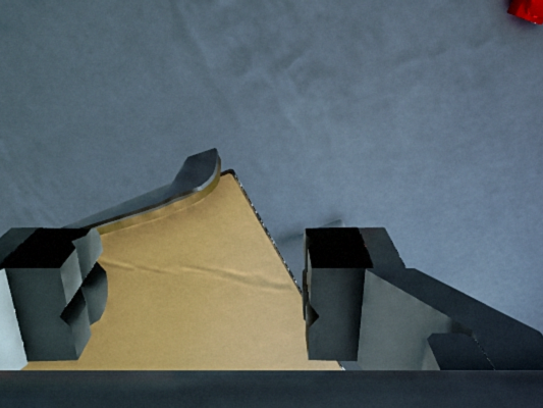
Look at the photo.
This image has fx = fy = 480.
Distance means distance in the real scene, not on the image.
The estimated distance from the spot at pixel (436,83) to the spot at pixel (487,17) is four centimetres.
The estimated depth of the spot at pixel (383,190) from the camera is thirty-one centimetres.
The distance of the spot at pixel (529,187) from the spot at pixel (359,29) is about fifteen centimetres.
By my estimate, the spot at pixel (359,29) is twenty-six centimetres from the camera.
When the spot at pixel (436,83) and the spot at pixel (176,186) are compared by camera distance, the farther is the spot at pixel (436,83).
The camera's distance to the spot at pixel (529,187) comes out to thirty-one centimetres.
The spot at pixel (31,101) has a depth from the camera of twenty-eight centimetres.
